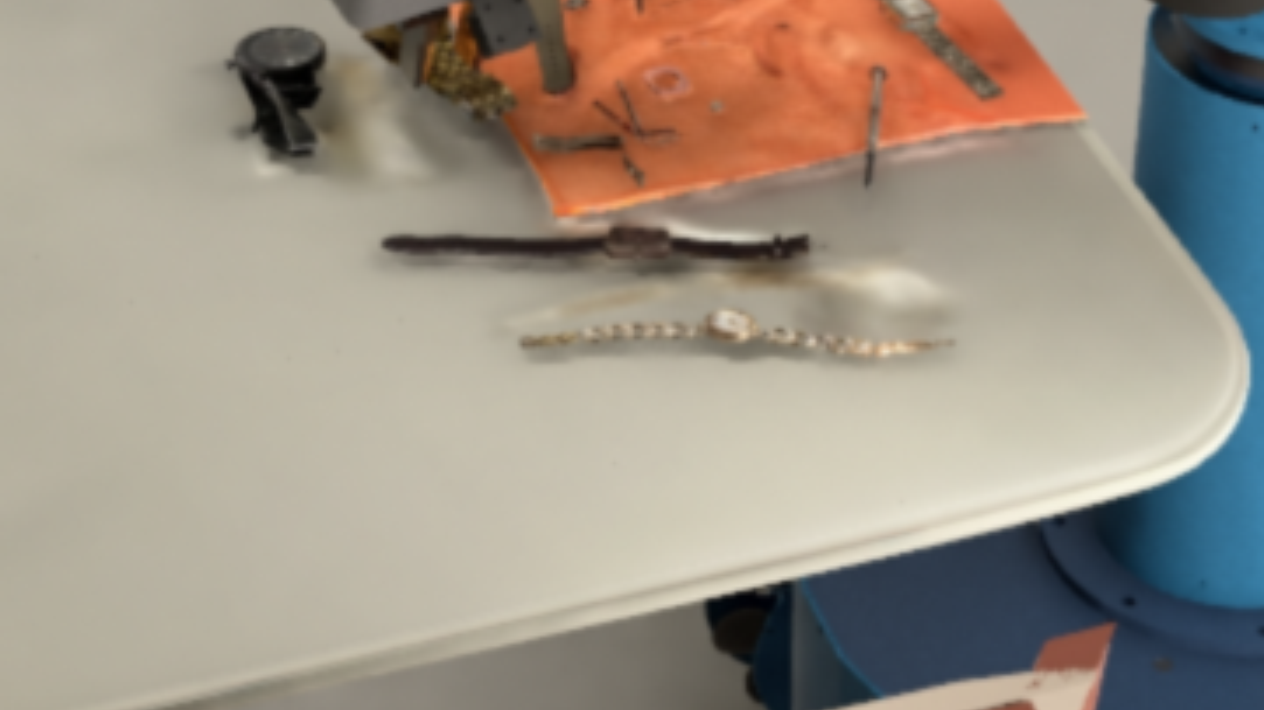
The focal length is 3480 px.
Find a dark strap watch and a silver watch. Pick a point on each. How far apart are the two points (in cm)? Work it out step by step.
Dark strap watch: pixel (653, 239), depth ≈ 162.4 cm
Silver watch: pixel (919, 12), depth ≈ 178.8 cm
Difference across the image ≈ 17.5 cm
Depth difference = 178.8 - 162.4 = 16.4 cm
Distance = sqrt(difference across the image^2 + depth difference^2) = sqrt(17.5^2 + 16.4^2) = 24.0 cm
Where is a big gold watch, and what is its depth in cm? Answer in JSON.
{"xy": [449, 82], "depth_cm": 168.2}
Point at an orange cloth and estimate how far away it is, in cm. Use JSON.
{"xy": [782, 120], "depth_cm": 171.8}
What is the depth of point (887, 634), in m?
2.16
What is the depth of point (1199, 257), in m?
2.04
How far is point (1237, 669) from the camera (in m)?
2.15
